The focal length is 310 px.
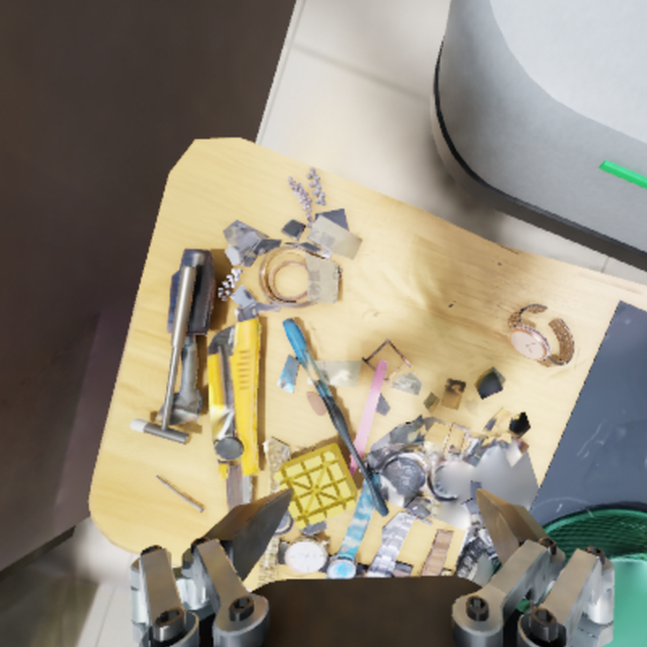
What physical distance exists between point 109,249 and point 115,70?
0.161m

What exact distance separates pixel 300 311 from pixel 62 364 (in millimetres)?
266

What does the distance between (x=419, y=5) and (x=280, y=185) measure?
1.578 feet

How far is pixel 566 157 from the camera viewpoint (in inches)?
11.49

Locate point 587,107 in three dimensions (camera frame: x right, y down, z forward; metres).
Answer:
(0.246, -0.193, 0.254)

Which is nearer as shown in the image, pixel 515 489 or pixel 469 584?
pixel 469 584

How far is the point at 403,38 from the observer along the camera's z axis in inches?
21.51

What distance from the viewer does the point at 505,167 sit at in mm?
360

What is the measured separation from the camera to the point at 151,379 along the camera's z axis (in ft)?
1.114

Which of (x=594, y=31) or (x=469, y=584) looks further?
(x=594, y=31)

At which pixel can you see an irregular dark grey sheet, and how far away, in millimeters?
[498,477], 249 millimeters

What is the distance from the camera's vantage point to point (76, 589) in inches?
25.59

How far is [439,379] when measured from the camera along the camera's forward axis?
0.271m

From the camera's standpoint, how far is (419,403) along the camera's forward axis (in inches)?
10.81

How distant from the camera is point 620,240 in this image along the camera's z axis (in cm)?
35.5

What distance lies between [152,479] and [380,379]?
248 mm

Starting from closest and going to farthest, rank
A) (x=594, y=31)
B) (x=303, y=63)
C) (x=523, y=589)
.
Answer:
(x=523, y=589)
(x=594, y=31)
(x=303, y=63)

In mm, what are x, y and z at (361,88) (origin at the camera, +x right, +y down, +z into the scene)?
(86, -368, 559)

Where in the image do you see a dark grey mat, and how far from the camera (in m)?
(644,435), 0.214 m
